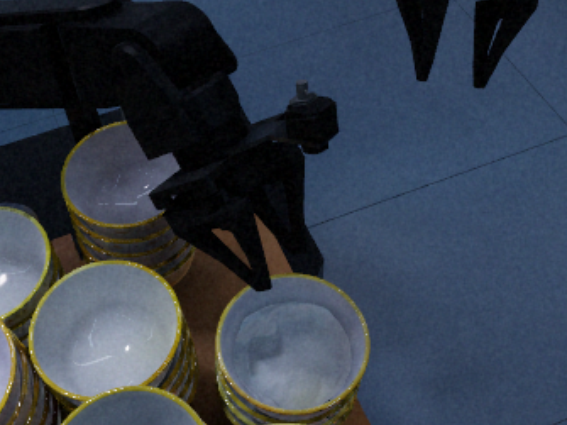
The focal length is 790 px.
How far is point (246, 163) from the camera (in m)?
0.533
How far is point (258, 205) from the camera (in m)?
0.602
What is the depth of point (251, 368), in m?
0.651
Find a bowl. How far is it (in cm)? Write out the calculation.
Position in the image: (97, 342)
Endpoints: (28, 345), (180, 313)
Apparent size = √((180 − 28)² + (345 − 313)²) = 155 px
True size ≈ 11.9 cm
Distance = focal length × true size / apparent size = 790 × 11.9 / 155 = 60.7 cm
